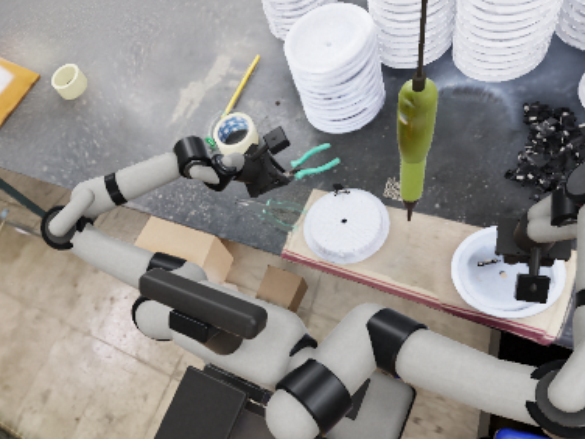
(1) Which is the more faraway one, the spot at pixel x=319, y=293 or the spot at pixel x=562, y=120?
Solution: Of the pair the spot at pixel x=319, y=293 and the spot at pixel x=562, y=120, the one farther out is the spot at pixel x=319, y=293.
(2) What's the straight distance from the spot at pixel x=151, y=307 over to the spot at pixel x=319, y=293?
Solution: Going straight from the spot at pixel x=151, y=307 to the spot at pixel x=319, y=293 covers 1.33 m.
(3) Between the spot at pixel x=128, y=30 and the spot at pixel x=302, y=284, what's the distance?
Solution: From the spot at pixel x=128, y=30 to the spot at pixel x=302, y=284 it is 1.11 m.
